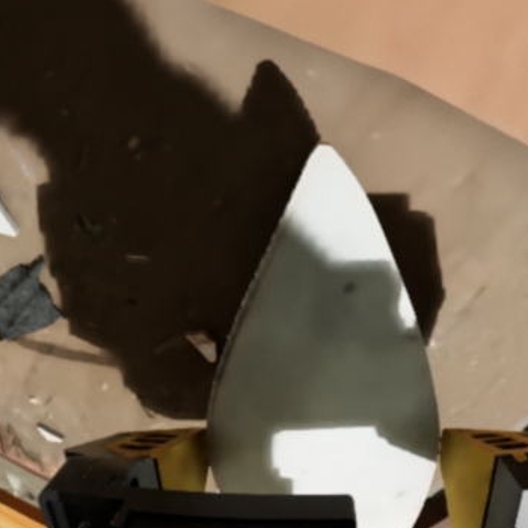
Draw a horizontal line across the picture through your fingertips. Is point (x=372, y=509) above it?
no
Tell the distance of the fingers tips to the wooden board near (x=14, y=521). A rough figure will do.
26 centimetres
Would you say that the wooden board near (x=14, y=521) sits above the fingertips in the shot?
no
